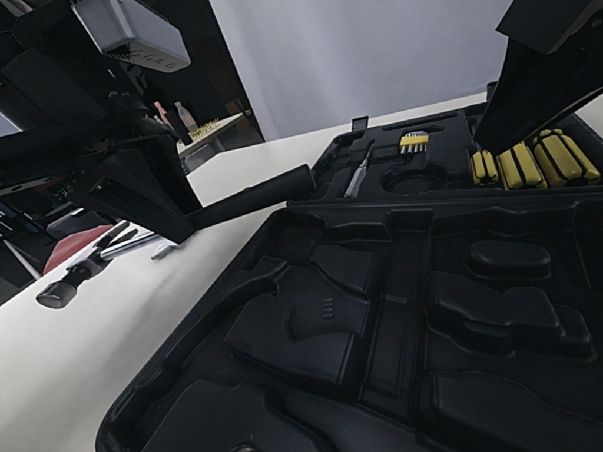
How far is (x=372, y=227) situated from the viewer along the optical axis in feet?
0.602

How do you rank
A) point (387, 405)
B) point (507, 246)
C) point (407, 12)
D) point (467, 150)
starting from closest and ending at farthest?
point (387, 405), point (507, 246), point (467, 150), point (407, 12)

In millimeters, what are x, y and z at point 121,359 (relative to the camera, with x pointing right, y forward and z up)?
(-167, 203, -124)

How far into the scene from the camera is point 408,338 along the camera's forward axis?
12.4 cm

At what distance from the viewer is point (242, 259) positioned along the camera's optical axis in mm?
205

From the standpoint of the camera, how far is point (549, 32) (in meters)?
0.068

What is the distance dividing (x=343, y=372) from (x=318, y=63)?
849mm

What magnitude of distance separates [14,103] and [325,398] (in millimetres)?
237

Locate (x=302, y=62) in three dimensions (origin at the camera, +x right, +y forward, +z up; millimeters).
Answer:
(5, 729, 547)

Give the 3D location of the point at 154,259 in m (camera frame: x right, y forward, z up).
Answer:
(-0.216, 0.322, -0.049)

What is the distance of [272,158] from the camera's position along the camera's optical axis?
19.98 inches

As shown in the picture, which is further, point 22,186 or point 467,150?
point 467,150

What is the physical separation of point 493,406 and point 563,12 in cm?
13.0

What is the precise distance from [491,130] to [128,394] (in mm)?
282

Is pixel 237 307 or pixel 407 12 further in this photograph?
pixel 407 12

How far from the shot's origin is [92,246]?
0.217 meters

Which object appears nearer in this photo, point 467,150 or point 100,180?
point 100,180

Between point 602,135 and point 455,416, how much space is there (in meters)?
0.297

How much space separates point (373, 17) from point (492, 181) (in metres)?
0.649

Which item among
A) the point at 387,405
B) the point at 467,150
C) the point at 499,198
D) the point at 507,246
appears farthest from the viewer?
the point at 467,150

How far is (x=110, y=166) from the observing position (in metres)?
0.133

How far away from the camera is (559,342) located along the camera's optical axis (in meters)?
0.094

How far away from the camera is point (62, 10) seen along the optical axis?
0.111 metres
